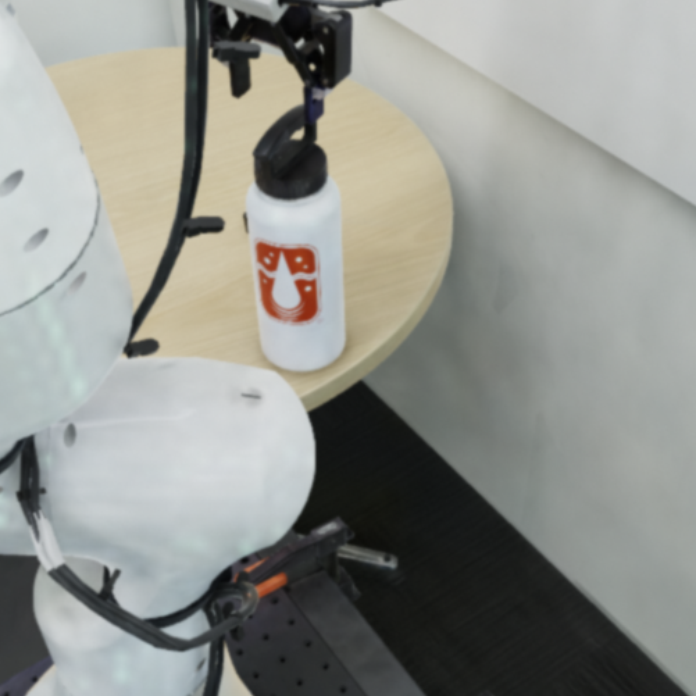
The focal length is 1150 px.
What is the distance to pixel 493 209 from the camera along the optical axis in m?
1.522

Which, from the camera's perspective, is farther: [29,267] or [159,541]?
[159,541]

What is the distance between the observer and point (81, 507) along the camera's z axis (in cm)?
57.1

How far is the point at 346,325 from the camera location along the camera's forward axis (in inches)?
49.20

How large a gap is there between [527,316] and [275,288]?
548mm

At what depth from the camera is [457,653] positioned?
1732 mm

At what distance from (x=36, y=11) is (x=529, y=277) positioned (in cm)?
97.6

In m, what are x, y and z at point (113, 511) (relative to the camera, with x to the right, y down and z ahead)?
(-0.118, 0.082, 0.571)

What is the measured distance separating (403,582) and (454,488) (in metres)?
0.211

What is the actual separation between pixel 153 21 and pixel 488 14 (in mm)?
937

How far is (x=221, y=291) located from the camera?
129.5cm

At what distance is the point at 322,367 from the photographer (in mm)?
1205

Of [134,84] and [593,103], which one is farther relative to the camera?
[134,84]

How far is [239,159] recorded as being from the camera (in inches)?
58.10

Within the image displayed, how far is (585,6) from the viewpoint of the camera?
1176mm

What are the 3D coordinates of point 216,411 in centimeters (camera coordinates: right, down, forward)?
(-6.6, 3.2, 57.5)

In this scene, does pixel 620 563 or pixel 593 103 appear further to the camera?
pixel 620 563
